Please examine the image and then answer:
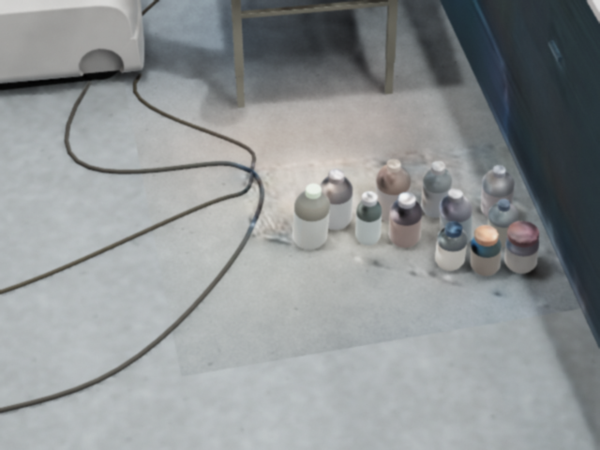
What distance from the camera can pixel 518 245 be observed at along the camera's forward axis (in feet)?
11.73

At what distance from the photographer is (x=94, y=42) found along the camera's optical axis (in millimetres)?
4083

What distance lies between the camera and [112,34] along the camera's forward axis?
13.367 ft

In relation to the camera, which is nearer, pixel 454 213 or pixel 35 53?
pixel 454 213

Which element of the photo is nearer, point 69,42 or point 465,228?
point 465,228

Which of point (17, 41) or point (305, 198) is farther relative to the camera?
point (17, 41)

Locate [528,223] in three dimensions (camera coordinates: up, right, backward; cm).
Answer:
(0.4, 57.9, -361.3)

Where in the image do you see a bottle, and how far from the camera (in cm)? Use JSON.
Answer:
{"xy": [524, 244], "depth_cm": 356.9}

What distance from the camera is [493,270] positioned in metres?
3.65

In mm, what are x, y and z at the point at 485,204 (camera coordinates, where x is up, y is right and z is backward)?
(53, 490, -3774)

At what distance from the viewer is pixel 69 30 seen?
4043 millimetres

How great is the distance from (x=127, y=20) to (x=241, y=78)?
0.36 metres

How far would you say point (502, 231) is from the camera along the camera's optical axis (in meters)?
3.68

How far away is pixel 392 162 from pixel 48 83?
3.745ft

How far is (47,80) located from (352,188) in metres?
1.07

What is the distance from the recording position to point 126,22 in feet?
13.31

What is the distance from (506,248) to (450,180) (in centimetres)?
24.6

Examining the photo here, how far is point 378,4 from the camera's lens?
3.94m
